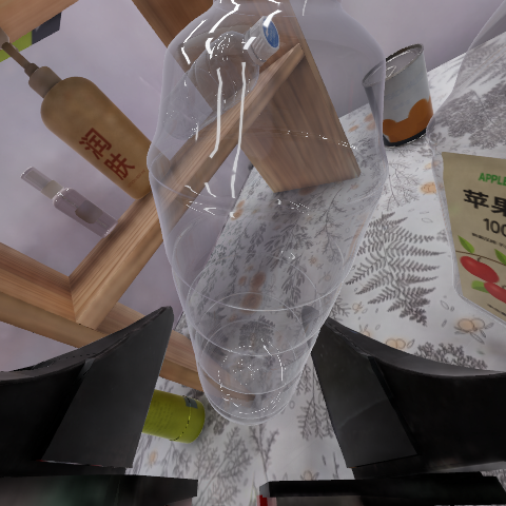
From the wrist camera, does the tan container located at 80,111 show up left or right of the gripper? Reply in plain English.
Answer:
Measured against the claw, the tan container located at 80,111 lies left.
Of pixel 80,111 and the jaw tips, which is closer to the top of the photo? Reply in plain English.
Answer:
Pixel 80,111 is closer to the top edge than the jaw tips.
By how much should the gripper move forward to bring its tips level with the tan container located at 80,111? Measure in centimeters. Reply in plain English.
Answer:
Along the gripper's pointing direction, the tan container located at 80,111 lies ahead of the fingertips by 20.1 cm.
